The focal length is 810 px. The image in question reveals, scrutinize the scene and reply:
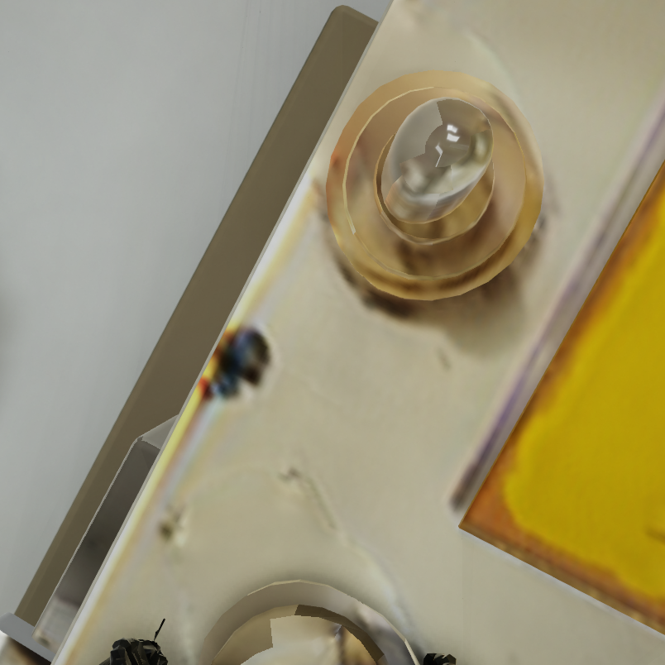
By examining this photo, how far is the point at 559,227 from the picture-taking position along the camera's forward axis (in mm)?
97

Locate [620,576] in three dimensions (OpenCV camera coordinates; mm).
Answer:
(34, 29, 96)

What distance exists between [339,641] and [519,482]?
2.8 cm

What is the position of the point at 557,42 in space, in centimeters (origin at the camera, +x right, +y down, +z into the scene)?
(2.6, -3.4, 9.6)

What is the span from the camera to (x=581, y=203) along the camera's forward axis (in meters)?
0.096

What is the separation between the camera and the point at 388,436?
98mm

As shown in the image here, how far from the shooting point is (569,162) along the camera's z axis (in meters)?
0.096

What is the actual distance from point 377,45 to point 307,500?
0.055 m

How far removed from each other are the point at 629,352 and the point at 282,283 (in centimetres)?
4.2

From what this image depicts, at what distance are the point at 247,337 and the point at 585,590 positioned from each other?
0.165ft

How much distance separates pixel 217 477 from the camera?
0.099 meters

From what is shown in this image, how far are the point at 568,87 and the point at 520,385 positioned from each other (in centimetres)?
3.5

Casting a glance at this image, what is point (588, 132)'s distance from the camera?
9.6cm

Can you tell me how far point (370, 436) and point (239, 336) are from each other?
20 millimetres

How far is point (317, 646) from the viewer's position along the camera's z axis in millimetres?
88

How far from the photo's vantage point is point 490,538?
0.097 m

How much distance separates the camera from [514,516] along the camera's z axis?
9.6cm

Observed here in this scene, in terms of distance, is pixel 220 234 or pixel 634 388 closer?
pixel 634 388

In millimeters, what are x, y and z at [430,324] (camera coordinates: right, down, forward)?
(12, -1, 97)

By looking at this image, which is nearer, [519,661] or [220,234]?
[519,661]

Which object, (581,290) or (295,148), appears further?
(295,148)
